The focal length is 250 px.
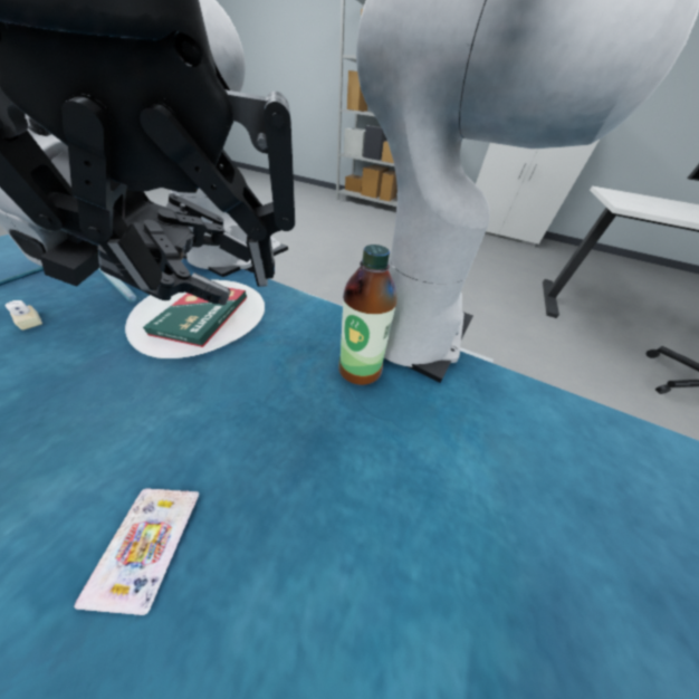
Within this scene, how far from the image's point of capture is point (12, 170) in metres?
0.12

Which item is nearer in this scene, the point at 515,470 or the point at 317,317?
the point at 515,470

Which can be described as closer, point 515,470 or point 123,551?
point 123,551

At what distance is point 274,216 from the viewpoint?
0.516 feet

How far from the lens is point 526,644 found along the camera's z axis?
19.8 cm

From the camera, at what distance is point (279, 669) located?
0.19 metres

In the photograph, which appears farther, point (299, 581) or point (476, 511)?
point (476, 511)

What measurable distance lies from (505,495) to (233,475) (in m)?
0.30

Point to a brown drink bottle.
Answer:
(366, 321)

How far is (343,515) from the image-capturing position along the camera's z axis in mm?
258

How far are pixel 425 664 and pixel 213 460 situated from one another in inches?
10.19

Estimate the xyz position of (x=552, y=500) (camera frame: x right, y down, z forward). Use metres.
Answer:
(0.231, 0.171, 0.275)

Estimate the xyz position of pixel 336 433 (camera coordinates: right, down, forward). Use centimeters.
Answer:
(-1.3, 10.7, 32.0)

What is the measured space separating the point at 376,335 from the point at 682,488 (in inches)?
16.44

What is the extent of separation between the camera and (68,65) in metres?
0.10

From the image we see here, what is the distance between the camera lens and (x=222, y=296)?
283 millimetres

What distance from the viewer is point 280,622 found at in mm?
205

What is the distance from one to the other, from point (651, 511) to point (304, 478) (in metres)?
0.39
